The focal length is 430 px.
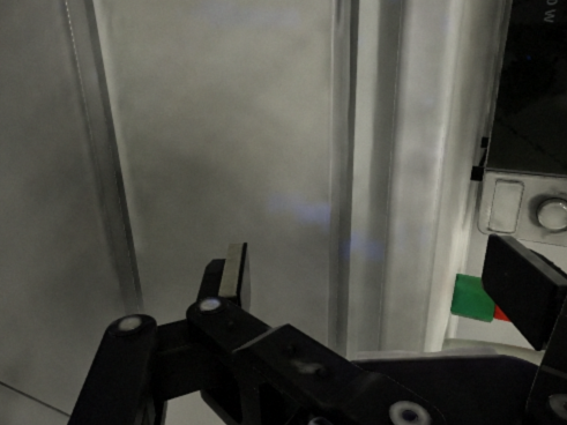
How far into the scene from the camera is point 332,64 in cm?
24.2

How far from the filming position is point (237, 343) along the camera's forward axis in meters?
0.10

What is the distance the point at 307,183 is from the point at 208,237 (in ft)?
0.32

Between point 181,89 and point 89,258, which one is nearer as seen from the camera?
point 181,89

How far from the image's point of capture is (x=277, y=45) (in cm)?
25.2

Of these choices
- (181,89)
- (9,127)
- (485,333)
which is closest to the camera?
(181,89)

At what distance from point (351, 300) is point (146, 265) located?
0.581ft

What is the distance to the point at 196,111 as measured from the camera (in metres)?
0.29

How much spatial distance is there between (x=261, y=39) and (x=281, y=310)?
18.4 centimetres

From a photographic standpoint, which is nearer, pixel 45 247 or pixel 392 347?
pixel 392 347

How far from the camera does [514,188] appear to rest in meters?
0.46

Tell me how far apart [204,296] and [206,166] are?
0.629 feet

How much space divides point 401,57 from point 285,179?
101mm

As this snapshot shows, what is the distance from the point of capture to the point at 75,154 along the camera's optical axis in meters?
0.36

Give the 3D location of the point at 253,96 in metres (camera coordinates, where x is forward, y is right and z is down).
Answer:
(0.270, -0.019, -0.072)

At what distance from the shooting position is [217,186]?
0.31 meters

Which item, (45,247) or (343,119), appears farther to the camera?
(45,247)

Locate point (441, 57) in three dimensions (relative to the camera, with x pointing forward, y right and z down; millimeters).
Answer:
(211, 77, -75)

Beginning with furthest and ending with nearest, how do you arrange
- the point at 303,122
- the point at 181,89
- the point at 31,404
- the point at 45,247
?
1. the point at 31,404
2. the point at 45,247
3. the point at 181,89
4. the point at 303,122

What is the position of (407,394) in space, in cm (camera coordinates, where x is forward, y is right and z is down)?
(7.2, 2.1, 3.0)

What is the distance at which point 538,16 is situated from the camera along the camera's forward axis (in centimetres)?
40.3

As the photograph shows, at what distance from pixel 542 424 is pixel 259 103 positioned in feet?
0.77

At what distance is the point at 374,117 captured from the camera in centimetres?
25.5
